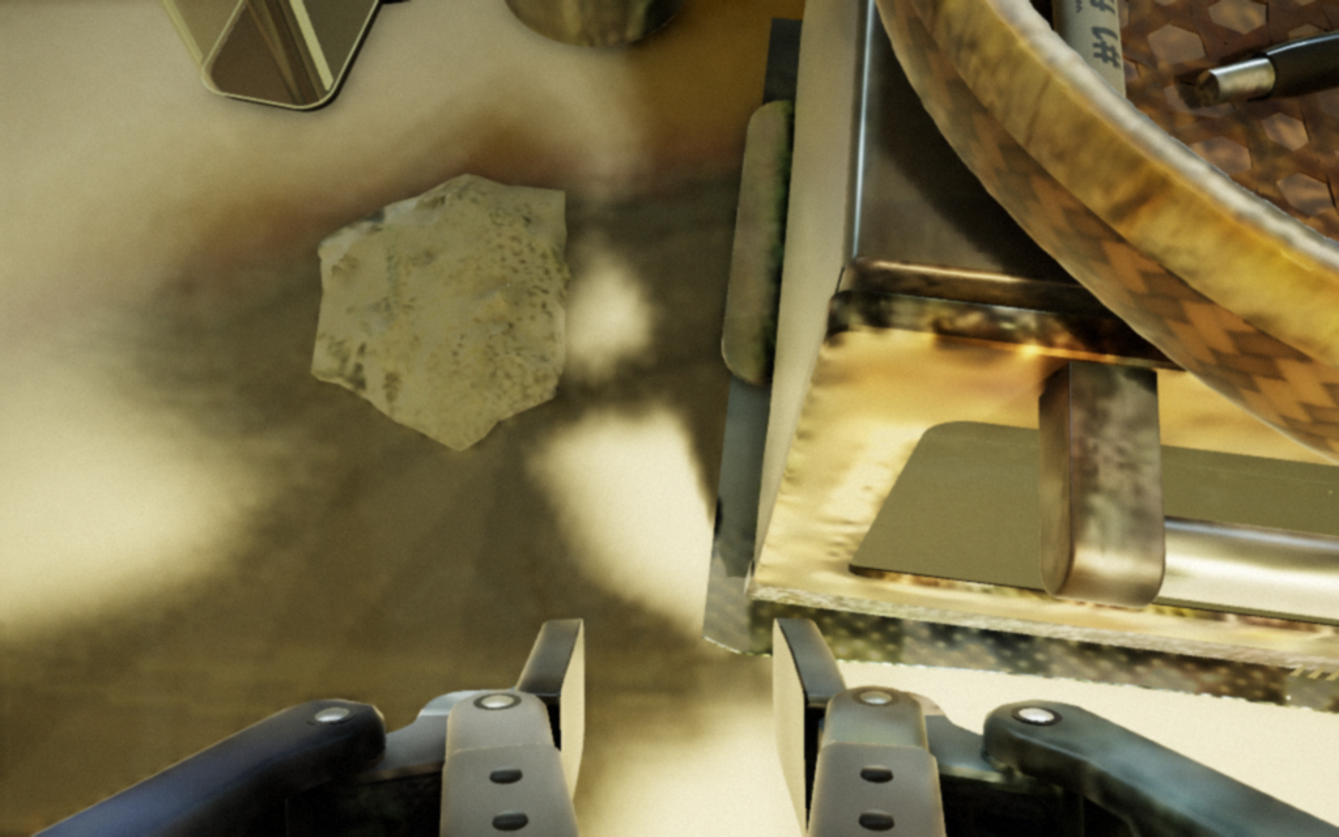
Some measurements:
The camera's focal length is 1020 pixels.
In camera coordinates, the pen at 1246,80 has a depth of 190 mm.
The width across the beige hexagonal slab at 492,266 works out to 115 mm.
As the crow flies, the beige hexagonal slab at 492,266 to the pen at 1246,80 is 349 mm.
